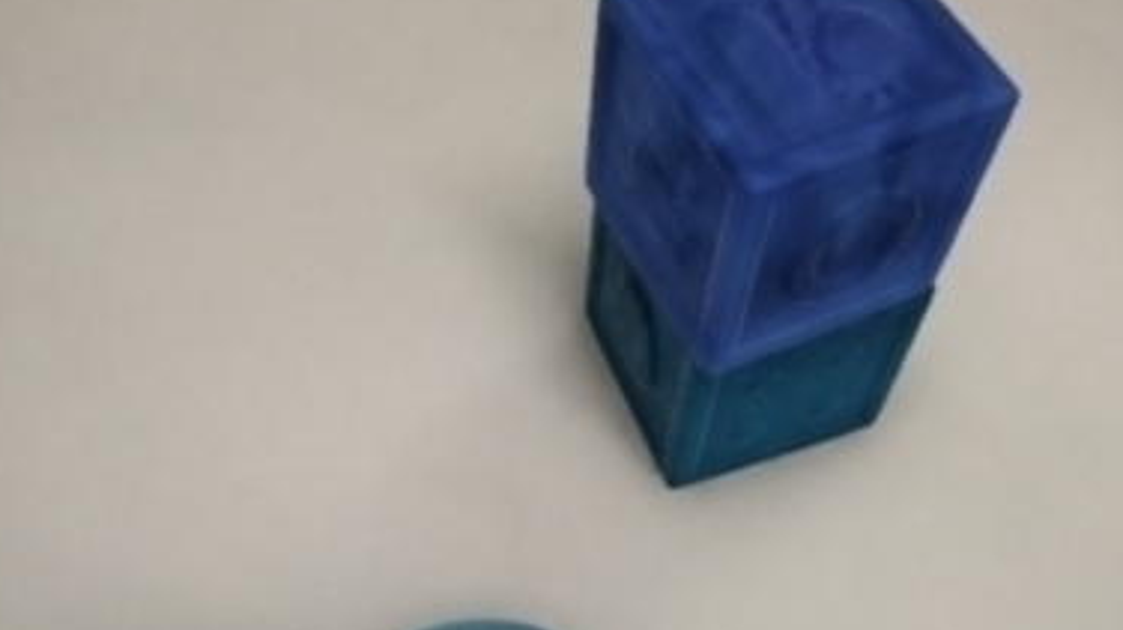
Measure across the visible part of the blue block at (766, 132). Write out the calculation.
Physical span ~ 8.0 cm
Edge pixels: (594, 201), (982, 46)
Span in pixels = sqrt((982 - 594)**2 + (201 - 46)**2) = 418 px
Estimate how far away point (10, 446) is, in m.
0.284
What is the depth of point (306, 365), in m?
0.299
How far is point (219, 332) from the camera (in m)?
0.302
